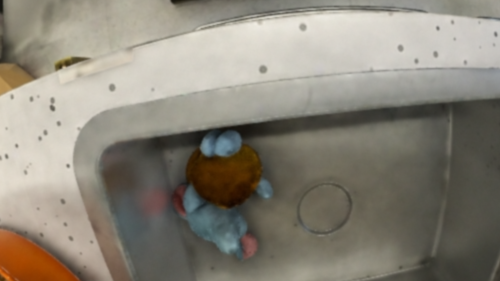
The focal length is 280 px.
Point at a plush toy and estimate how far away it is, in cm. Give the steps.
Position in the image: (214, 190)
Edges: (206, 239), (248, 146)
Size in the image = √((248 − 206)² + (239 − 146)²) = 102 px
Actual size ≈ 5.9 cm
Depth = focal length × actual size / size in the image = 280 × 5.9 / 102 = 16.2 cm
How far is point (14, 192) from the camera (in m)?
0.14
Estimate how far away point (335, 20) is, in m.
0.09
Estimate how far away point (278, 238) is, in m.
0.20
